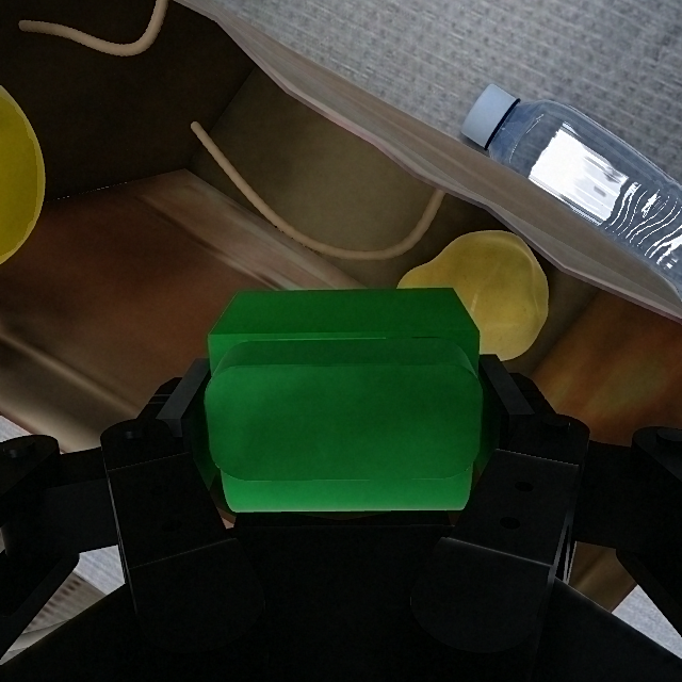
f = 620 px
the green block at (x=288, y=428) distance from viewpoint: 127 mm
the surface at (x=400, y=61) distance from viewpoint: 400 mm
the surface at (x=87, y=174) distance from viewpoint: 338 mm
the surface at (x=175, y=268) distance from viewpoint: 319 mm
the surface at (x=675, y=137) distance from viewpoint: 370 mm
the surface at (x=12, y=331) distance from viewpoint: 221 mm
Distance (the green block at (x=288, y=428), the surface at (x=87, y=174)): 270 mm
